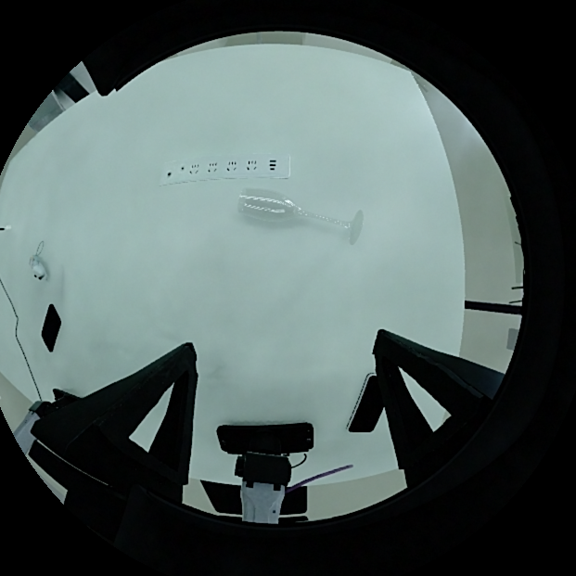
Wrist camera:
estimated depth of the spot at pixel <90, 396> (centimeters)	3.8
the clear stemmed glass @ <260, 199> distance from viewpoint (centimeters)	33.0
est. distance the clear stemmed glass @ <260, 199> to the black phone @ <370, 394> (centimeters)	44.0
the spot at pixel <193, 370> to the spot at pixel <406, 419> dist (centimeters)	10.1
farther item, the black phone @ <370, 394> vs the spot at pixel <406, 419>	black phone @ <370, 394>
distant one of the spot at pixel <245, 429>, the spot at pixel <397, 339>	spot at pixel <245, 429>
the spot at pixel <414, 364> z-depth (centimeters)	6.3
